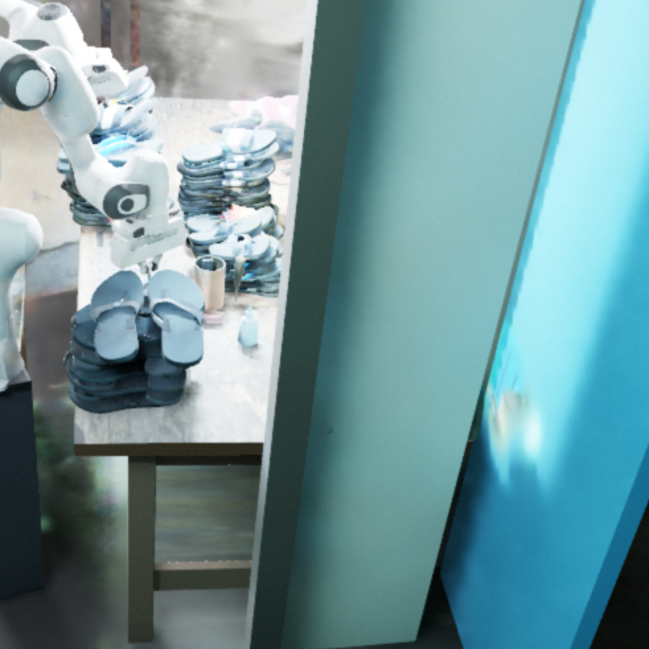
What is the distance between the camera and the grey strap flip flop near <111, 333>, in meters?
2.14 meters.
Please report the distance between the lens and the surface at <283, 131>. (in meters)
It's roughly 3.27 meters from the lens.
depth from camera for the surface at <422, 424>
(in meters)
About 2.23 meters.
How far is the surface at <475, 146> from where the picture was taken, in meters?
That's 1.89 meters.
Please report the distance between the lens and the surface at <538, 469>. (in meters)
It's 2.19 meters away.
